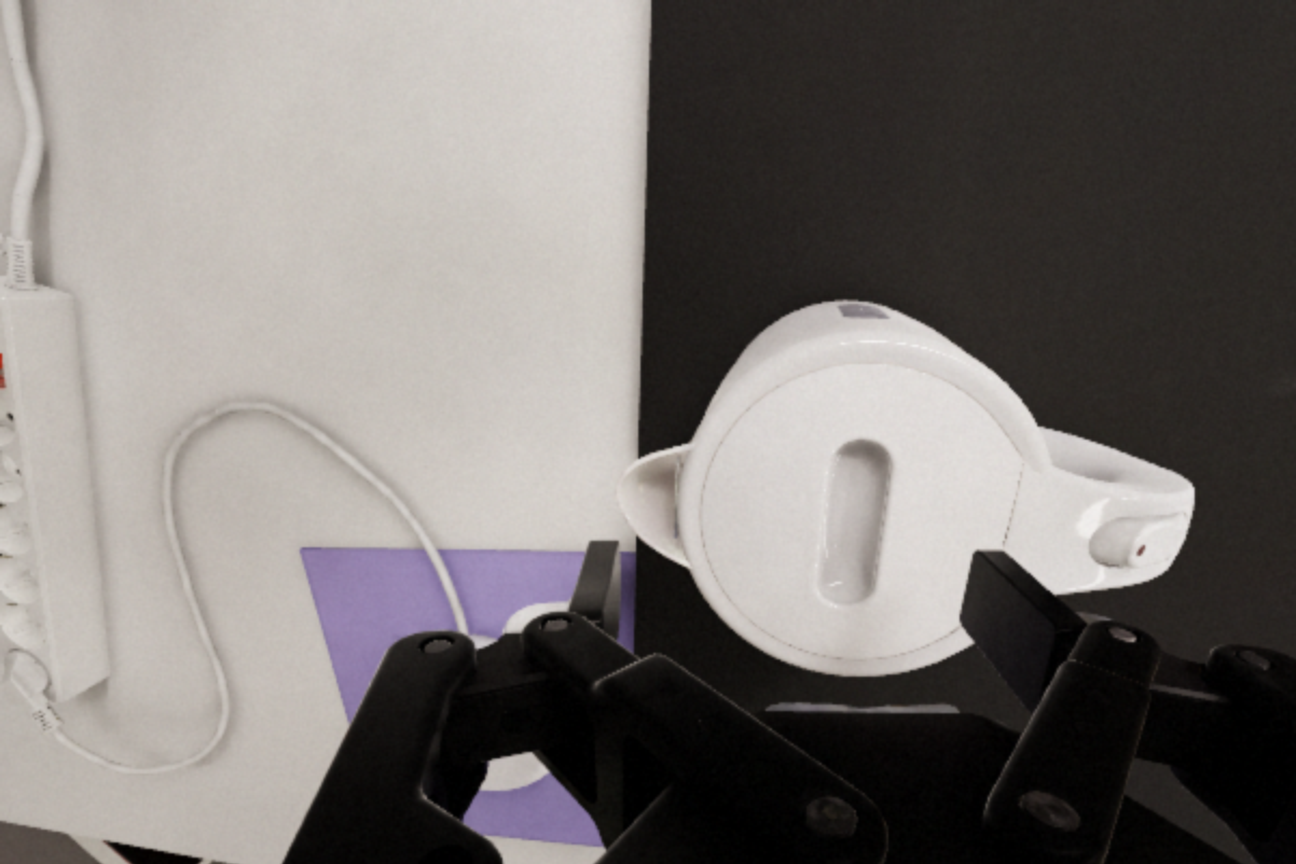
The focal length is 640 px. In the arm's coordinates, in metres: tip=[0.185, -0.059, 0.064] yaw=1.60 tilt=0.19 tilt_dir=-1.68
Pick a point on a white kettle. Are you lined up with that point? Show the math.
White kettle: pixel (801, 453)
Spot straight below the gripper: (788, 507)
Error right in the picture ~ 0.003 m
Error up in the picture ~ 0.018 m
Picture right, in the arm's axes = (cos(yaw), sin(yaw)) = (cos(1.60), sin(1.60)) = (-0.029, 1.000)
Picture up, in the arm's axes = (-sin(yaw), cos(yaw)) = (-1.000, -0.029)
Move = error right * picture right + error up * picture up = 0.003 * (-0.029, 1.000) + 0.018 * (-1.000, -0.029) = (-0.018, 0.002) m
New position = tip + move = (0.185, -0.059) + (-0.018, 0.002) = (0.167, -0.057) m
Length of the move = sqrt((-0.018)**2 + 0.002**2) = 0.018 m
Lined up (within 0.02 m)? 0.018 < 0.02, so yes
